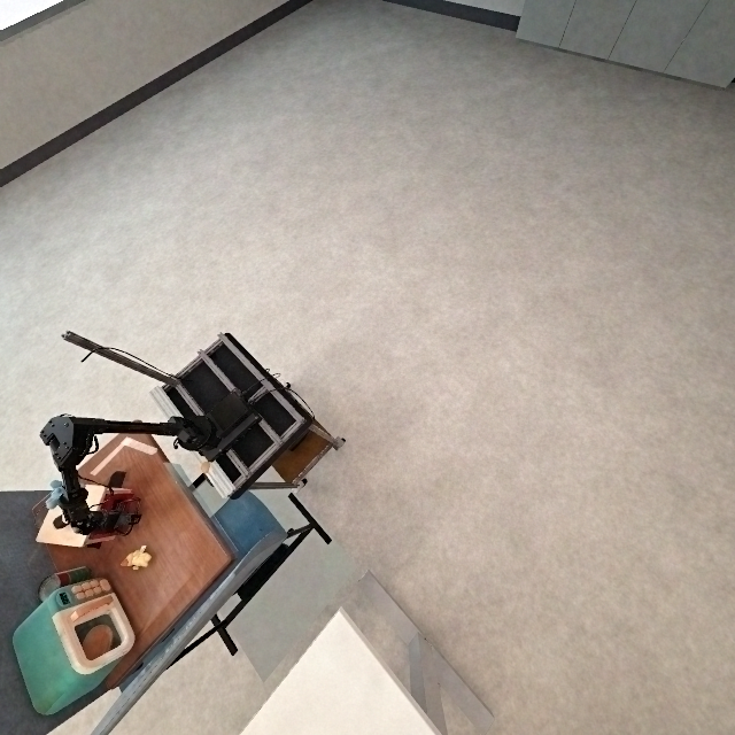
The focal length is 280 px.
[INFO] depth of the teal toy microwave near x=63, y=657: 0.62 m.
[INFO] depth of pixel x=492, y=594: 1.21 m.
[INFO] depth of pixel x=489, y=370: 1.59 m.
[INFO] depth of pixel x=208, y=536: 0.82 m.
[INFO] depth of pixel x=446, y=608: 1.21 m.
[INFO] depth of pixel x=478, y=561: 1.26 m.
[INFO] pixel x=350, y=357 camera distance: 1.71 m.
